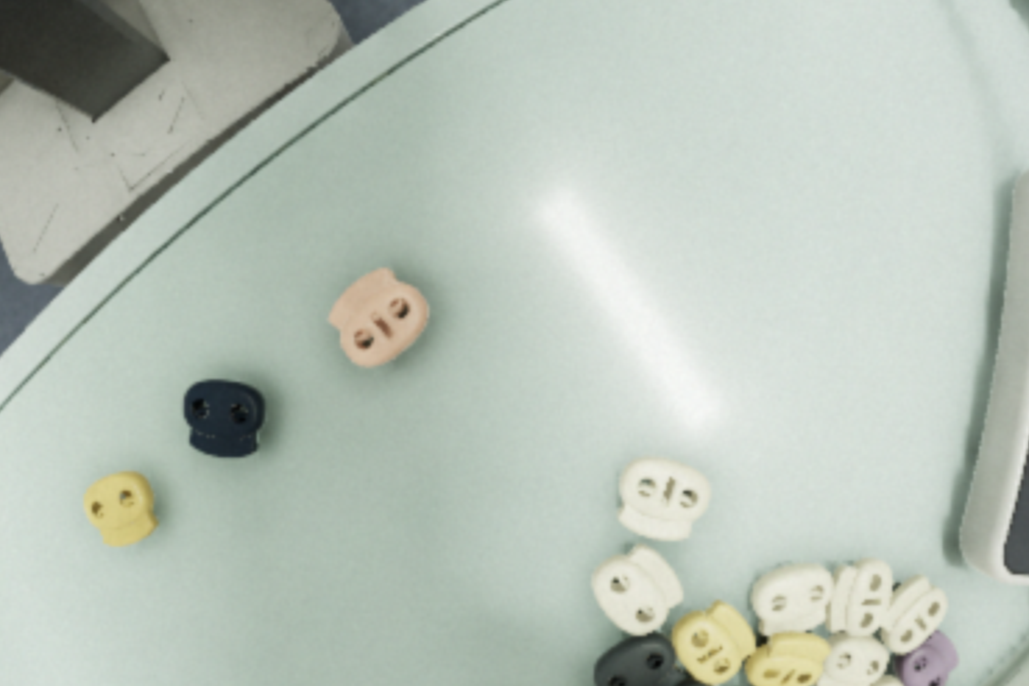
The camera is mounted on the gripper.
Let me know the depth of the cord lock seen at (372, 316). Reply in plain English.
From where the picture was taken, the cord lock seen at (372, 316) is about 5.4in away.

